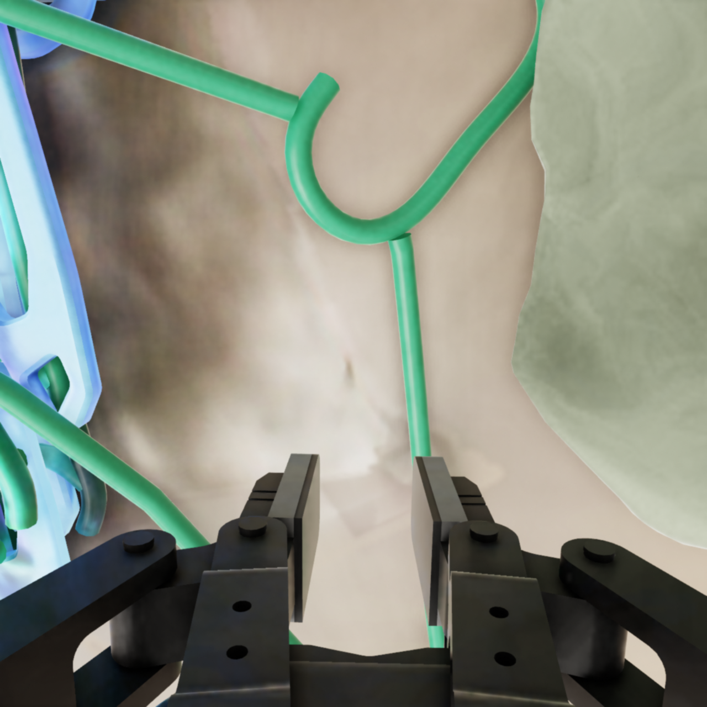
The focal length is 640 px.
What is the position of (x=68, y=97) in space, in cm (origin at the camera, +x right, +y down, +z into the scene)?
(-9.4, -8.5, 21.2)

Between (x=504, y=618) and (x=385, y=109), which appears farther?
(x=385, y=109)

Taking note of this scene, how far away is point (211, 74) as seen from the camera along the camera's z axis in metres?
0.161

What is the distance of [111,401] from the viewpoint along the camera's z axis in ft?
0.744

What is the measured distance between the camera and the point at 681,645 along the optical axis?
3.38 inches

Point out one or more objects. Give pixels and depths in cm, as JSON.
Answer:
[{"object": "green plastic hanger", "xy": [306, 191], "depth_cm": 17.5}]

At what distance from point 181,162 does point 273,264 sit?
0.147 feet

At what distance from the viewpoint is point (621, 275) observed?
0.181 m

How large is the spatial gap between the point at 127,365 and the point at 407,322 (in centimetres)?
10.0

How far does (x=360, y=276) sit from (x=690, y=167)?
4.01 inches

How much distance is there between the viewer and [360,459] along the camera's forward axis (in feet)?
0.765

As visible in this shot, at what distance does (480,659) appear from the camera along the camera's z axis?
7.4cm

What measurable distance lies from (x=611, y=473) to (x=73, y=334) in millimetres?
153

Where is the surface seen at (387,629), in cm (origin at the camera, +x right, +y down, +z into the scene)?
(1.3, 10.8, 25.0)

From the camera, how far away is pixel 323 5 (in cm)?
20.7

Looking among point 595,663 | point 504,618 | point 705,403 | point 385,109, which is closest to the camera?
point 504,618

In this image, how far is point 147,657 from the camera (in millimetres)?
106

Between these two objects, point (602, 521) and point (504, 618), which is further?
point (602, 521)
